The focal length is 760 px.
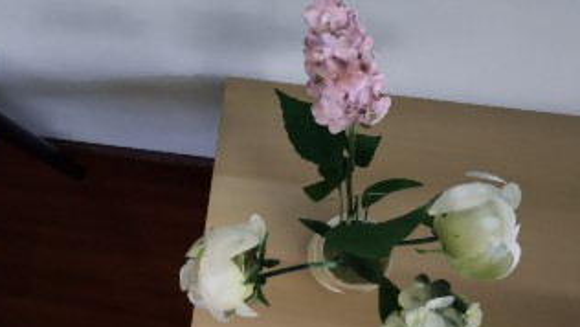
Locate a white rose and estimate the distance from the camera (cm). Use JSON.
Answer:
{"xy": [237, 267], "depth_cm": 70.5}

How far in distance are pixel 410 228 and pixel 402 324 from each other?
0.297 feet

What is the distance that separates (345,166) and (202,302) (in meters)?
0.187

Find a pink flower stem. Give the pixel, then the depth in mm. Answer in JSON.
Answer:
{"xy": [362, 85], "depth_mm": 588}

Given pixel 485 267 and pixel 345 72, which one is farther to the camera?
pixel 485 267

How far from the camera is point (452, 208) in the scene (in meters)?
0.683

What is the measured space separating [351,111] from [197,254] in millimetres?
204

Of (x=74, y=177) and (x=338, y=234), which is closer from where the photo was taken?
(x=338, y=234)

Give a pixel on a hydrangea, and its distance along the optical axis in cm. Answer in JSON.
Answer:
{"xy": [443, 324], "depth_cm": 64.7}

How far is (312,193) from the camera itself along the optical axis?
0.709 meters

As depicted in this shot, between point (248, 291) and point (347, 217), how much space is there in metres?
0.131

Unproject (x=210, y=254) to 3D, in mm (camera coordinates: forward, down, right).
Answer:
(671, 81, -71)

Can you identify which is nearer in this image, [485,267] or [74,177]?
[485,267]

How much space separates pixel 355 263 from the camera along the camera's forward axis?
0.733 metres

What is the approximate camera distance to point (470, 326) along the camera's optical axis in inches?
28.02

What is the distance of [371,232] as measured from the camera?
2.162 ft

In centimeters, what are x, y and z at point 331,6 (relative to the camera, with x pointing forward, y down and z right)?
(55.9, -11.5, 3.0)

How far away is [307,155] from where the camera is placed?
68.9cm

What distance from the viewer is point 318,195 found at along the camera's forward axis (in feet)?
2.333

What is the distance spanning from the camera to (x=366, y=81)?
23.13 inches
